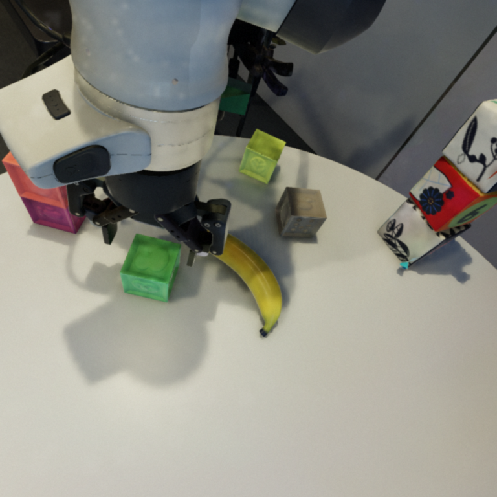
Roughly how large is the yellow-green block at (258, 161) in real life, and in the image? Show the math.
Actual span ≈ 7.4 cm
Endpoints: (251, 177), (270, 135)
Span in pixels = √((270 − 251)² + (177 − 135)²) = 46 px
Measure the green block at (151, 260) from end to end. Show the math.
Actual span ≈ 7.5 cm
Endpoints: (142, 296), (157, 238)
Span in pixels = √((157 − 142)² + (296 − 238)²) = 60 px
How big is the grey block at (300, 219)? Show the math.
Actual span ≈ 7.4 cm
Endpoints: (299, 237), (302, 188)
Span in pixels = √((302 − 299)² + (237 − 188)²) = 49 px
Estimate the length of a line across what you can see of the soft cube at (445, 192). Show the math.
Actual span ≈ 10.1 cm
Endpoints: (425, 174), (475, 219)
Span in pixels = √((475 − 425)² + (219 − 174)²) = 67 px
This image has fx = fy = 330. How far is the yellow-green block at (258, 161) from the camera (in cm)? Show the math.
Depth = focal length × actual span / span in pixels = 330 × 7.4 / 46 = 53.1 cm
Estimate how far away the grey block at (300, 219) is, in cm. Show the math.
Depth = focal length × actual span / span in pixels = 330 × 7.4 / 49 = 49.8 cm
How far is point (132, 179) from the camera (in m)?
0.23
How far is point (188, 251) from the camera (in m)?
0.45
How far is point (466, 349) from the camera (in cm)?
47.4
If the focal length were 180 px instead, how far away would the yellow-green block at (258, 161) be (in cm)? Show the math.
Depth = focal length × actual span / span in pixels = 180 × 7.4 / 46 = 29.0 cm
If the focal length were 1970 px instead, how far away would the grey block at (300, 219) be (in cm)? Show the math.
Depth = focal length × actual span / span in pixels = 1970 × 7.4 / 49 = 297.5 cm
